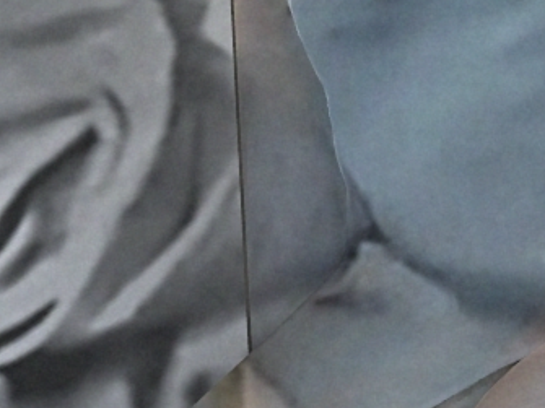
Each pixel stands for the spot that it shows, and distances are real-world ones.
**Question:** How far apart, point to point, are the point at (x=498, y=347) and the point at (x=179, y=150)?
**Answer:** About 8.5 cm.

**Question:** Compare the point at (x=428, y=363) with the point at (x=179, y=150): which one is closer to the camera?
**Answer:** Closer: the point at (x=428, y=363)

**Question:** Could you figure out which of the point at (x=192, y=369) and the point at (x=204, y=184) is farther away?
**Answer:** Farther: the point at (x=204, y=184)

